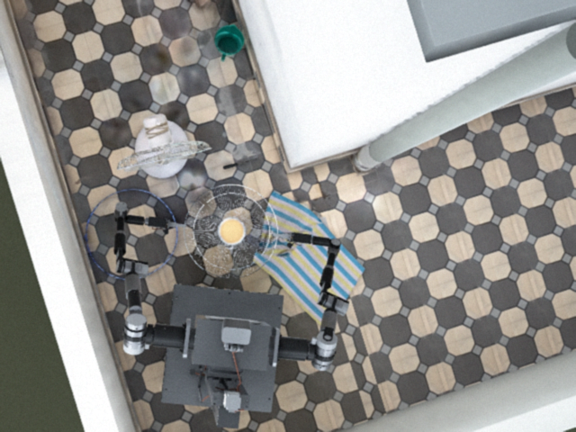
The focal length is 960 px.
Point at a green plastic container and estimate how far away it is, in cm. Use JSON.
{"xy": [227, 45], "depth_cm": 480.4}
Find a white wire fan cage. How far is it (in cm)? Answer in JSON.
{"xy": [230, 235], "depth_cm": 445.4}
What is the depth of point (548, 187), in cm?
497.6
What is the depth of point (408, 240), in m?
4.874
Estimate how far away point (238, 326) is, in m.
3.668
